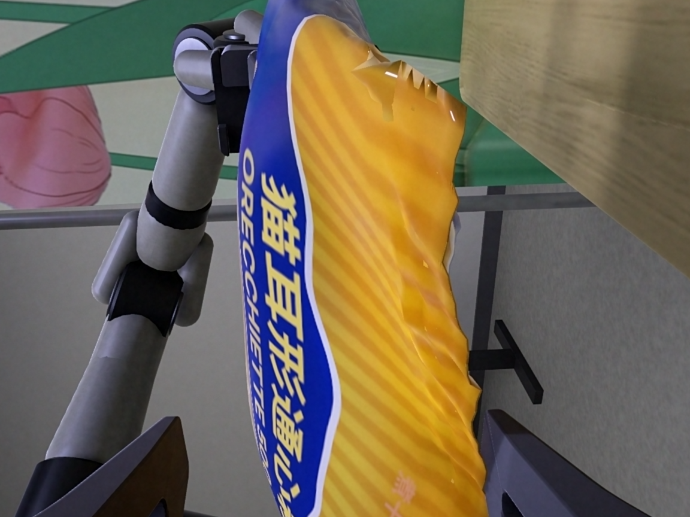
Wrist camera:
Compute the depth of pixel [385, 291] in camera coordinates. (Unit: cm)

10.9 centimeters.

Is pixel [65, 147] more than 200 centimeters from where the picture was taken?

No.

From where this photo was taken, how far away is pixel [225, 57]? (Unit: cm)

34.3 centimeters.

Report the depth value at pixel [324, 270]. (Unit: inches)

5.2 inches.

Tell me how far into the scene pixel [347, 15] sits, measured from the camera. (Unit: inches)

5.6 inches.

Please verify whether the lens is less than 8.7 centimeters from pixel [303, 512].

No.

